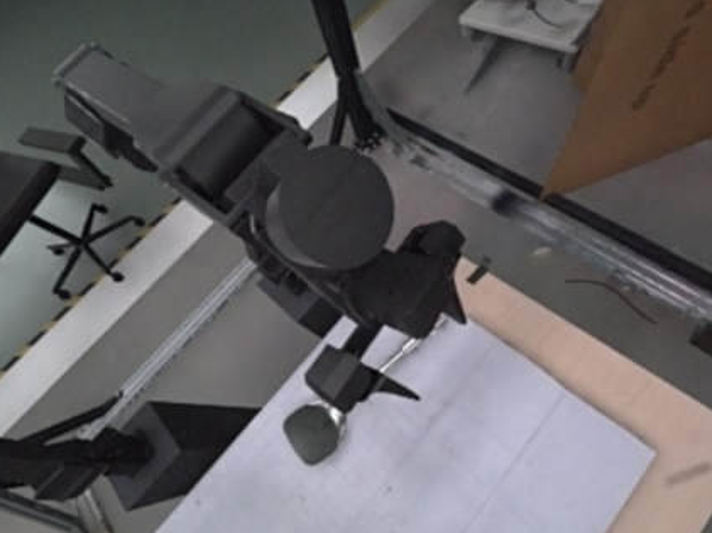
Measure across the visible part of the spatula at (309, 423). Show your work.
True size ≈ 9.7 cm
Edges: (295, 409), (336, 449)
Apparent size = √((336 − 295)² + (449 − 409)²) = 57 px
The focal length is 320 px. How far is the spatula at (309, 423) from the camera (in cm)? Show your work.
Depth = focal length × true size ÷ apparent size = 320 × 9.7 ÷ 57 = 54.5 cm
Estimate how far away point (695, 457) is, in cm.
44.7
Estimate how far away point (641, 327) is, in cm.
108.2
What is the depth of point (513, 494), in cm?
46.1
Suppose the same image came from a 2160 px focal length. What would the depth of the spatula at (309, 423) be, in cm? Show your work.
Depth = focal length × true size ÷ apparent size = 2160 × 9.7 ÷ 57 = 367.6 cm
